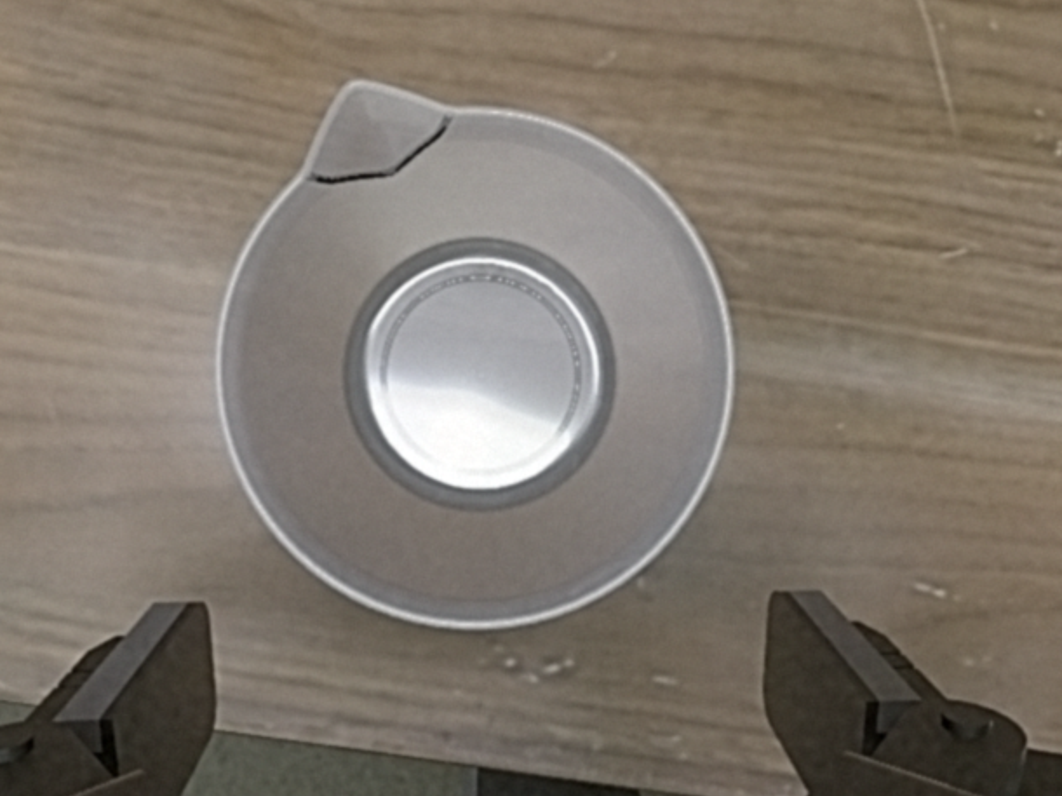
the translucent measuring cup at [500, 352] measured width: 8 cm
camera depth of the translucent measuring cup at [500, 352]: 23 cm
